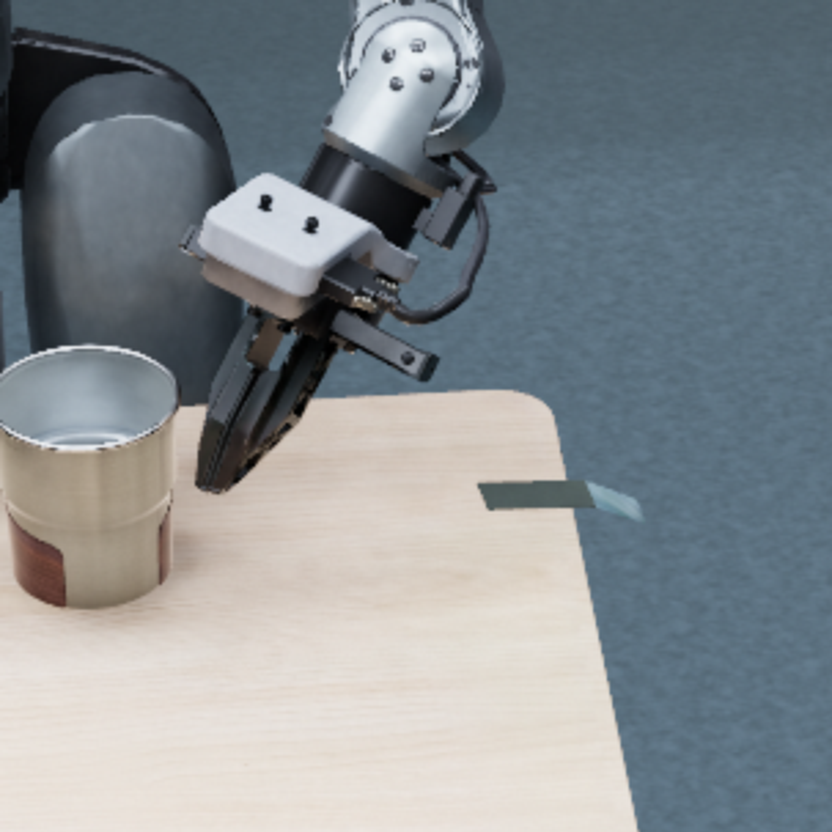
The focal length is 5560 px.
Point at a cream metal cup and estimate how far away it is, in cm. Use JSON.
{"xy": [105, 410], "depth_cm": 228.9}
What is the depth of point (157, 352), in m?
2.453
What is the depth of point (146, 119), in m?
2.443
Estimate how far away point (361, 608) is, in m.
2.274
